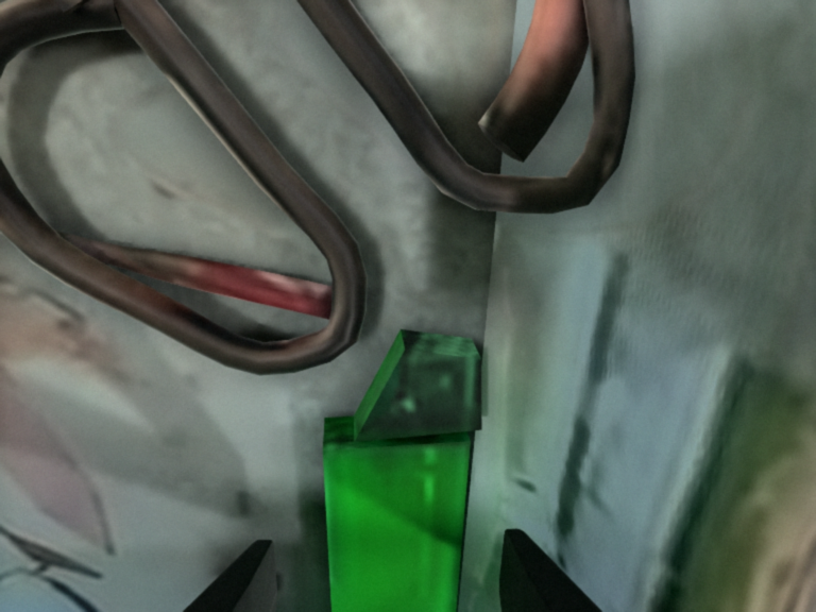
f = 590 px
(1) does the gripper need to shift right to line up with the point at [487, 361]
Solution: yes
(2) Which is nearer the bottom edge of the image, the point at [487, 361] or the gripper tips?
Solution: the gripper tips
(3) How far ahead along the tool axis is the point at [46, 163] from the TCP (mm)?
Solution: 7 millimetres
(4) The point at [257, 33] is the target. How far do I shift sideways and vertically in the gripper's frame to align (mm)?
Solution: left by 18 millimetres, up by 87 millimetres
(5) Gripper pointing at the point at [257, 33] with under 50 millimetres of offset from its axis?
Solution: no
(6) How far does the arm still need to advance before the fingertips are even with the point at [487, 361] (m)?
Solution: 0.013 metres
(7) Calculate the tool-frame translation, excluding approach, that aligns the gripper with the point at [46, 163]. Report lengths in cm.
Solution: left by 5.0 centimetres, up by 6.9 centimetres
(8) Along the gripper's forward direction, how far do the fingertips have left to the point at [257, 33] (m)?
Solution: 0.010 metres
